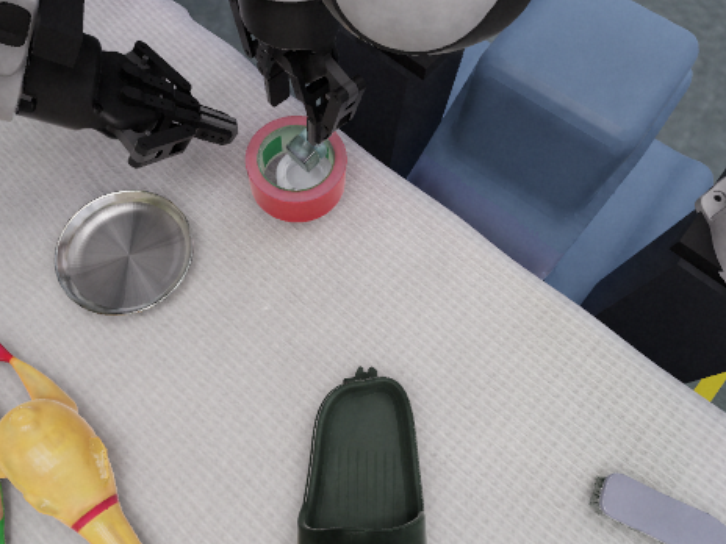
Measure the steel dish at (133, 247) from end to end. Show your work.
Physical size ≈ 13.7 cm
Edge pixels: (55, 252), (193, 252)
Size in the image = 193 − 55 = 138 px
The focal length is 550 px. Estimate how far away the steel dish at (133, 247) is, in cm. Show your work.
Distance from the camera = focal length × physical size / size in the image = 550 × 13.7 / 138 = 54.6 cm
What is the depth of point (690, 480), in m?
0.502
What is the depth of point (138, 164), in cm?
44.5
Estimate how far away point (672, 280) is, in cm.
60.5
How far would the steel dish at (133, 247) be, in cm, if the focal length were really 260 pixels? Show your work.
Distance from the camera = focal length × physical size / size in the image = 260 × 13.7 / 138 = 25.8 cm
